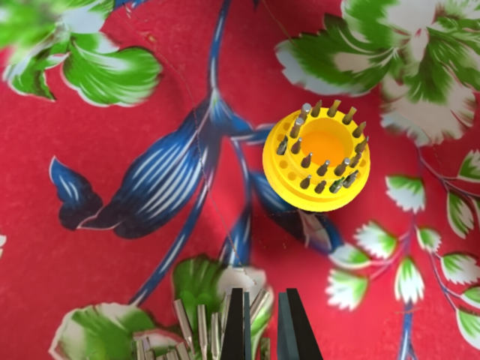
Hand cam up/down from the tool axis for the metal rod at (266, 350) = down
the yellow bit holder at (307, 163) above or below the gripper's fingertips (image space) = above
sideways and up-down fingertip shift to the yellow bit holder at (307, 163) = right: 0.022 m, up: 0.054 m
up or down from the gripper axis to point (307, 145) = up
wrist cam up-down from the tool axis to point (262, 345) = down: 0.022 m
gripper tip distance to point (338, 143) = 0.099 m
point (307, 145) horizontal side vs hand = right
